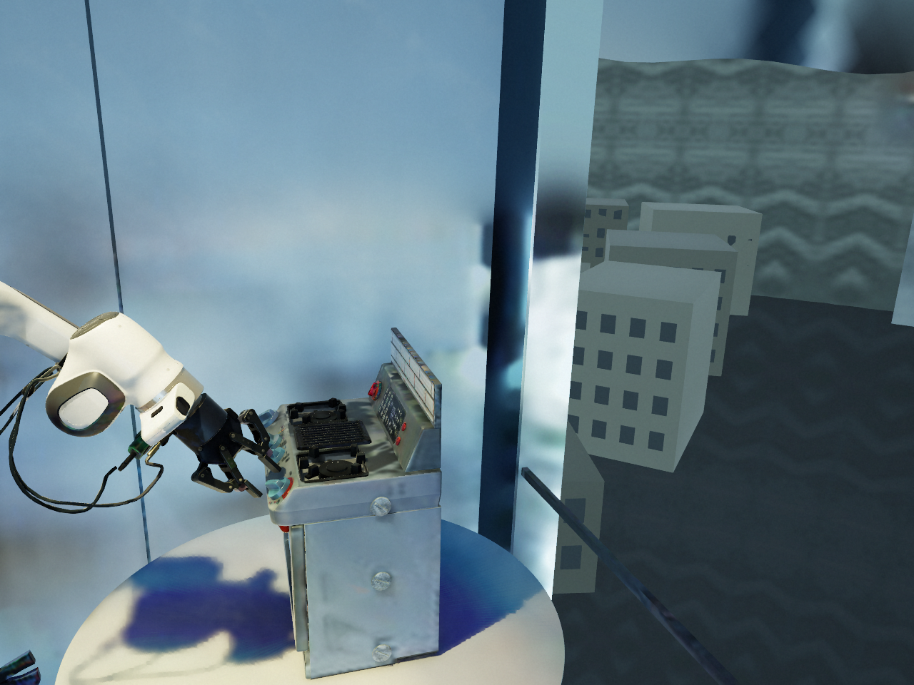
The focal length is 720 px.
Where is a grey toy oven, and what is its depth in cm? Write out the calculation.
Position in the image: (352, 588)
Endpoints: (268, 511), (440, 495)
Apparent size = sqrt((440 - 268)^2 + (511 - 495)^2) = 173 px
Physical size: about 27.7 cm
Distance from the camera = focal length * physical size / apparent size = 720 * 27.7 / 173 = 115.3 cm
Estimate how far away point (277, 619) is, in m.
1.374
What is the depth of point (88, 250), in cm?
172.4
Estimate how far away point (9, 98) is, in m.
1.583
